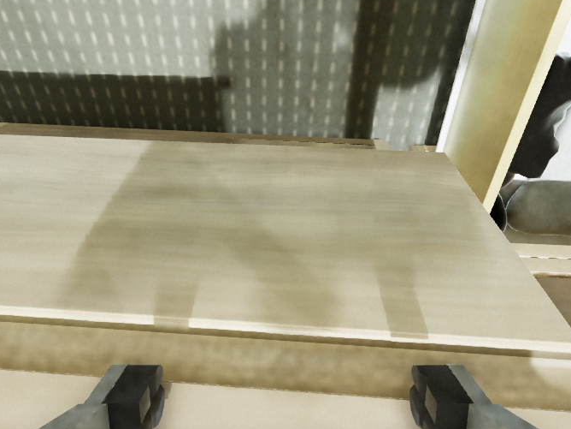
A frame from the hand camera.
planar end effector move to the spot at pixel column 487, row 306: right: 3 in; up: 0 in
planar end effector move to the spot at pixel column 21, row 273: left: 5 in; up: 1 in
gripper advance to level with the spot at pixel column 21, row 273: 2 in
